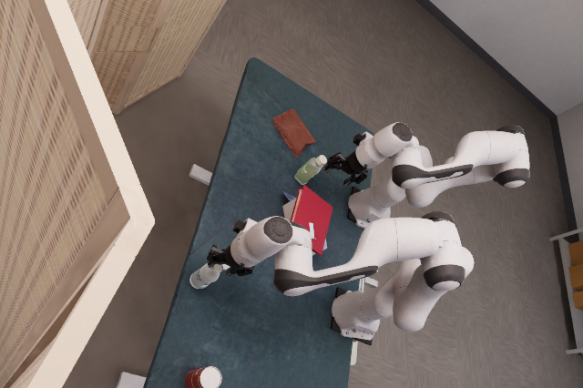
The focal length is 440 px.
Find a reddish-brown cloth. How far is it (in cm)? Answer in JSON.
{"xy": [295, 138], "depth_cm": 185.7}
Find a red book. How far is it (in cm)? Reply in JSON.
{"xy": [307, 205], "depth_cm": 161.3}
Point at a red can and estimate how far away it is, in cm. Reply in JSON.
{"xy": [207, 374], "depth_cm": 121.8}
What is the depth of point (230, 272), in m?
1.283
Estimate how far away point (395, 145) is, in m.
1.364
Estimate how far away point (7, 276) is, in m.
0.873
